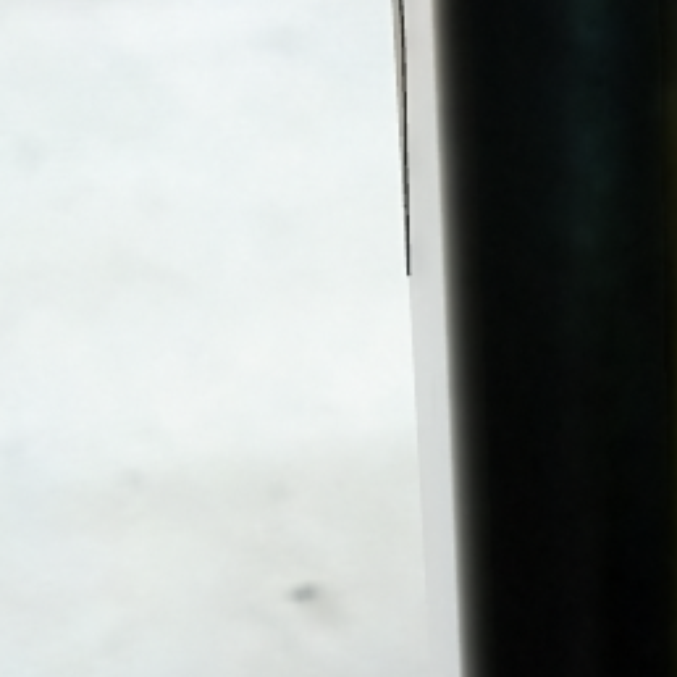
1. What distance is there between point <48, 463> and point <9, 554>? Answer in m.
Estimated: 0.05 metres.
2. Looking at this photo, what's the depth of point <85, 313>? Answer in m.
It's roughly 1.83 metres from the lens.
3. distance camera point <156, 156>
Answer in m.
About 1.90 metres.
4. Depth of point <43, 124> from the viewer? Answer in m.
That's 1.92 metres.
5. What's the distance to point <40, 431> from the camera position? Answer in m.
Roughly 1.78 metres from the viewpoint.
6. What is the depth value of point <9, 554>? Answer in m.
The depth is 1.72 metres.
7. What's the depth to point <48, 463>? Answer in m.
1.76 metres from the camera.
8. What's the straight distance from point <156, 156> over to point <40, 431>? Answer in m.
Looks like 0.16 metres.
